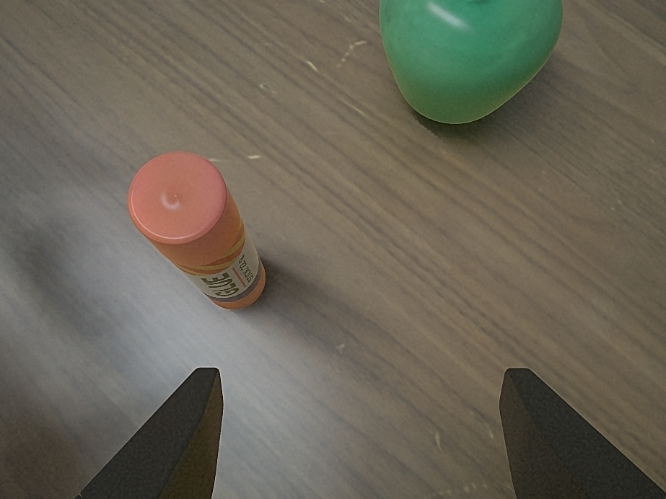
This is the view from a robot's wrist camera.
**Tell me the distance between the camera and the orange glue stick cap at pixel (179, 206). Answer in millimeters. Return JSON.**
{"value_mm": 168}

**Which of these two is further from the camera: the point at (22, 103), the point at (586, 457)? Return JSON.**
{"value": "point at (22, 103)"}

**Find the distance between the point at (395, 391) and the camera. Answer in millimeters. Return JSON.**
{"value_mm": 257}

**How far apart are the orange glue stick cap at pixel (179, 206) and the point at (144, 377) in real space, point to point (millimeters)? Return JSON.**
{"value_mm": 117}

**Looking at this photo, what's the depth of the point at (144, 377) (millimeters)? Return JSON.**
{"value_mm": 258}

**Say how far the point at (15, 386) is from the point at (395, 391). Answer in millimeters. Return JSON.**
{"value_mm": 156}

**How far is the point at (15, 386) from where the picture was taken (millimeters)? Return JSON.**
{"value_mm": 258}

